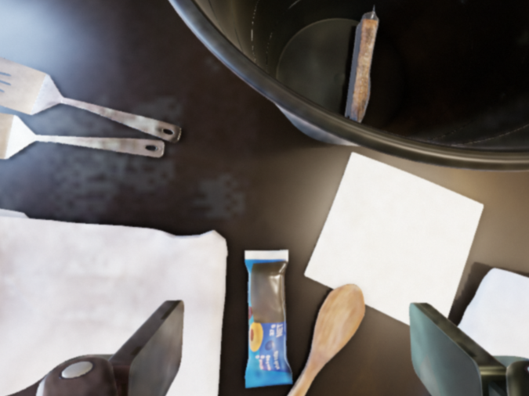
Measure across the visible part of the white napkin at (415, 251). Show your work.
Real size ≈ 16.7 cm
Opposite edges: (327, 217), (463, 270)
Size in the image = √((463 - 327)² + (270 - 217)²) = 146 px
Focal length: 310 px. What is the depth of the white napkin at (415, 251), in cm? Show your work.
Depth = focal length · real size / size in the image = 310 · 16.7 / 146 = 35.5 cm
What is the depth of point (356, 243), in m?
0.358
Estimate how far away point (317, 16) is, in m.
0.383
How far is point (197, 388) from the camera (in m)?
0.322
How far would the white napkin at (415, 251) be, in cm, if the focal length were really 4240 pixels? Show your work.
Depth = focal length · real size / size in the image = 4240 · 16.7 / 146 = 485.0 cm
